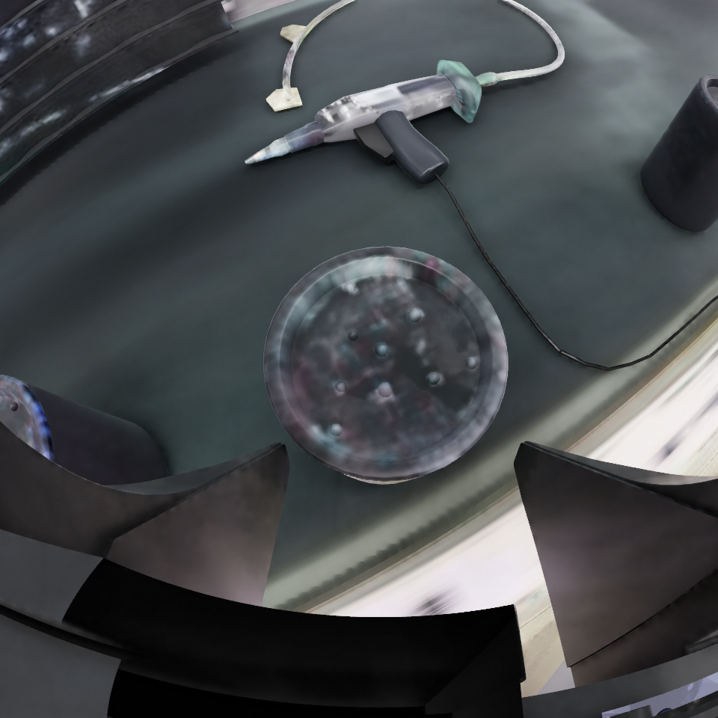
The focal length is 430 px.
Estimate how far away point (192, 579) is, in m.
0.06
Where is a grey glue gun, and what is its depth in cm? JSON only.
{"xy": [351, 115], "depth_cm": 25.2}
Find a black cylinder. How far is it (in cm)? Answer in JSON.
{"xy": [372, 320], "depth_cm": 13.3}
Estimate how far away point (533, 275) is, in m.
0.24
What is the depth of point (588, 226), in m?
0.25
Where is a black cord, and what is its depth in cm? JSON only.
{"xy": [597, 367], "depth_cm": 22.2}
